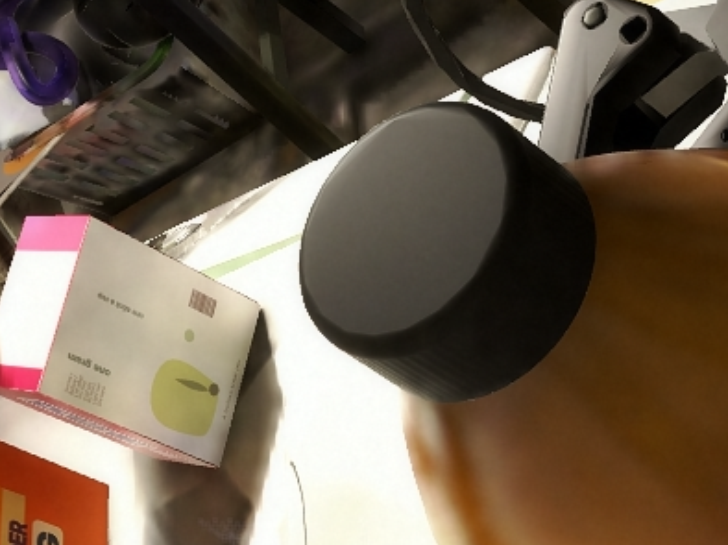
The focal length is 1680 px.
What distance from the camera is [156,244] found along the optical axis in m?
1.23

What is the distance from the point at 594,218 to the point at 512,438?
25 millimetres

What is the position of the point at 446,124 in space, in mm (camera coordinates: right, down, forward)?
(8, -15, 174)

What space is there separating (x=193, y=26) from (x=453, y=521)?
6.492ft

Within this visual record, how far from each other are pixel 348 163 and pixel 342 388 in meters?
0.78

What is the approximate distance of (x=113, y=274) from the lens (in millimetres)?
957

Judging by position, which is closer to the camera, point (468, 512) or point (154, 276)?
point (468, 512)

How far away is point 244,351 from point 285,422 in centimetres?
7.0

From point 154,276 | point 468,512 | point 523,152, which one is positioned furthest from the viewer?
point 154,276

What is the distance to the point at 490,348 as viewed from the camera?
0.550 ft

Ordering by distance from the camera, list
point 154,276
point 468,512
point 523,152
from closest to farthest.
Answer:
1. point 523,152
2. point 468,512
3. point 154,276

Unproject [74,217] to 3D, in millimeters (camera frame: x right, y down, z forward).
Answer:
(-164, -31, 957)

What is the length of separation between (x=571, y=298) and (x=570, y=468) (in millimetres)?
21

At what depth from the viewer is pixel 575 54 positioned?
31.2cm

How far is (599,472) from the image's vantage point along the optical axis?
0.18 metres

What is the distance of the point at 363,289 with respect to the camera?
17.2 centimetres

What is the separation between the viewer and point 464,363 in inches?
6.65

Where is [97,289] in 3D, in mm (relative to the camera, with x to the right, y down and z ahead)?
(-150, 9, 947)

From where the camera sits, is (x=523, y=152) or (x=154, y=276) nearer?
(x=523, y=152)

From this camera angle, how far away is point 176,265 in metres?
0.99

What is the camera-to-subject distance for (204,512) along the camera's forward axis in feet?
3.28
